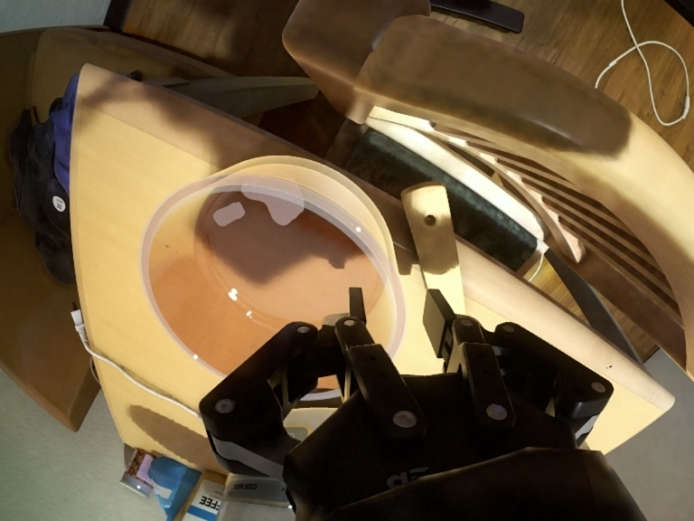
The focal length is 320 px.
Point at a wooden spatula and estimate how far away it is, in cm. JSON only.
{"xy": [442, 255], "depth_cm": 19.1}
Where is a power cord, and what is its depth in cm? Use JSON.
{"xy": [79, 317], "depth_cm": 33.4}
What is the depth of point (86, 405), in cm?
54.3
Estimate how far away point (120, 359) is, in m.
0.338
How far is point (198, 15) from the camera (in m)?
0.712
